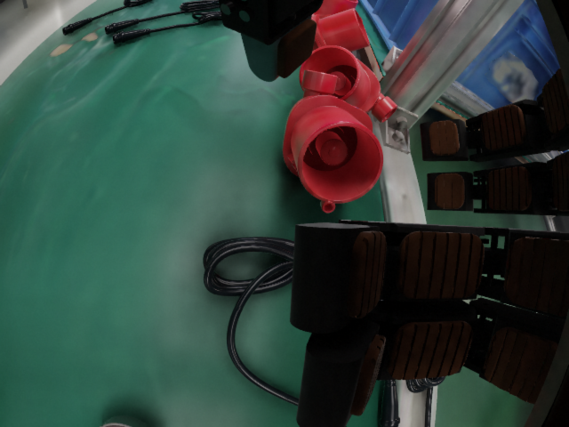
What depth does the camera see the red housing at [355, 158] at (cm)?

15.9 cm

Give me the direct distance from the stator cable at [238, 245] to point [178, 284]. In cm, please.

3.9 cm

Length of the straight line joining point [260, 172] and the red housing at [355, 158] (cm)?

6.2 cm

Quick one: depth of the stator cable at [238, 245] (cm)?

12.7 cm

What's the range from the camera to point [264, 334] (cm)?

12.6 cm

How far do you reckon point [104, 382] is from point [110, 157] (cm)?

13.4 cm

